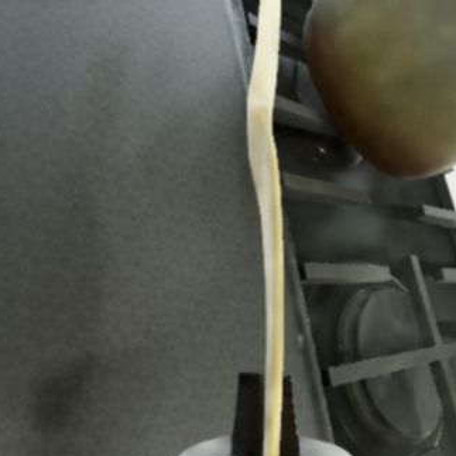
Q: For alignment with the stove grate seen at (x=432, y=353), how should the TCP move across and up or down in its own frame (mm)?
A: Right 117 mm; down 72 mm.
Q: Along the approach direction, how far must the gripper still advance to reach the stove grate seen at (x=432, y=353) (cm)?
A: 16.4 cm.
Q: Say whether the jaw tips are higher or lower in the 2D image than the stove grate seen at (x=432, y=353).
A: Lower.
